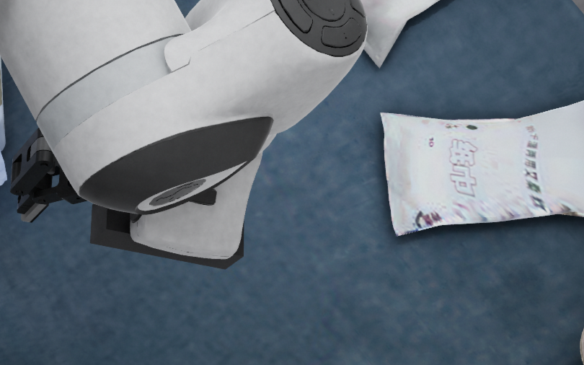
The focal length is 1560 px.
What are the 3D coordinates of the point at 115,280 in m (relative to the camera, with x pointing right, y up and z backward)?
(-0.147, -0.081, -1.299)

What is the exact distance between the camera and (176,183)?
0.800 metres

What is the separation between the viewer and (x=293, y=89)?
823mm

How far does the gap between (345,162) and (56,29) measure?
23.54 inches

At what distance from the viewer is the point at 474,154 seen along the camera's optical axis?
4.413 feet

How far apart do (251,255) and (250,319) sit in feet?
0.180

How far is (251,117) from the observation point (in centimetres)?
82.3

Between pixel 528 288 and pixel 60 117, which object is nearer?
pixel 60 117

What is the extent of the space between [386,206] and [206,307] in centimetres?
18.1

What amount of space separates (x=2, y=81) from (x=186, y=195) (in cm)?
53.6

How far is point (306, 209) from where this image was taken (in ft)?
4.406

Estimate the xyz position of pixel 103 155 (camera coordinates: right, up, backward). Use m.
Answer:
(-0.095, 0.014, -0.787)

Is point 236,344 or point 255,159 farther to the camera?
point 236,344

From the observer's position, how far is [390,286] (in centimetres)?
133.3

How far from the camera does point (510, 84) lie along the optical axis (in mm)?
1407

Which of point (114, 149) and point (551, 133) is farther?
point (551, 133)

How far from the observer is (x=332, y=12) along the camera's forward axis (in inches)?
32.28
